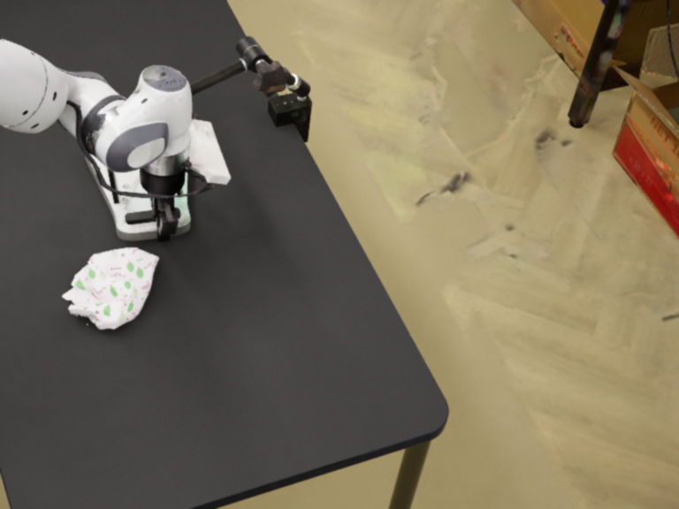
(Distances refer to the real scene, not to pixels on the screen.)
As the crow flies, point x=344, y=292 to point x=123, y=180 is 0.4 metres.
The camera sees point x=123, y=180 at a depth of 2.2 metres.
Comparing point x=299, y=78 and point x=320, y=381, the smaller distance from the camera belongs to point x=320, y=381.
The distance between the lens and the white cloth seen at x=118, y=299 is 2.0 metres.
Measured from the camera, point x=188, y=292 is 2.1 metres away.
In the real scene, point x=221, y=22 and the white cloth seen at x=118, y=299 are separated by 0.8 metres, point to point.
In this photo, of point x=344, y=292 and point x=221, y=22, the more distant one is point x=221, y=22.
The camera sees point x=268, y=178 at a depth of 2.3 metres.
